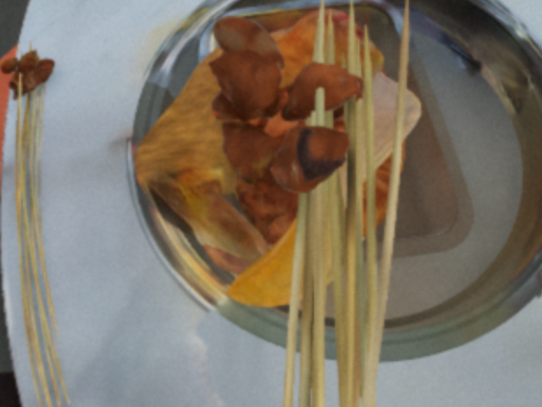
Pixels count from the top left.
* **closer: the spot at pixel 507,49 or the spot at pixel 360,221:** spot at pixel 360,221
* **the spot at pixel 239,142 depth (from camera) (mm):** 134
* **closest between the spot at pixel 334,257 and the spot at pixel 413,58:** spot at pixel 334,257
* **how much farther the spot at pixel 467,148 is than the spot at pixel 385,258 (mm):** 248
